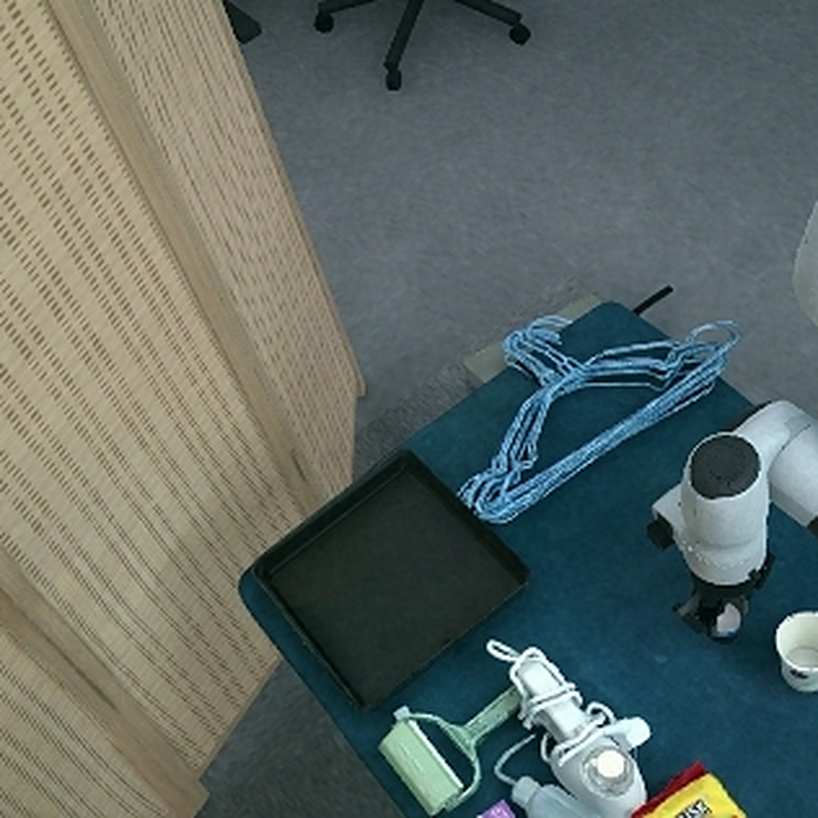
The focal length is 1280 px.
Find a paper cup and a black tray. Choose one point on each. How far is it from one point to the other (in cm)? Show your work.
Paper cup: pixel (814, 635), depth ~ 152.1 cm
Black tray: pixel (415, 565), depth ~ 172.8 cm
Difference across the image ~ 47.1 cm
Depth difference = 172.8 - 152.1 = 20.7 cm
Total distance = sqrt(difference across the image**2 + depth difference**2) = sqrt(47.1**2 + 20.7**2) = 51.4 cm
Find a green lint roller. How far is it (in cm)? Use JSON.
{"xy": [433, 772], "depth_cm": 149.7}
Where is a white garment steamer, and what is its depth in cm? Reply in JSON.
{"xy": [627, 736], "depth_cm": 146.8}
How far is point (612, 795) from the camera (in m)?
1.406
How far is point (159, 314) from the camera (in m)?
1.828
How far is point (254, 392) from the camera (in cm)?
209.4
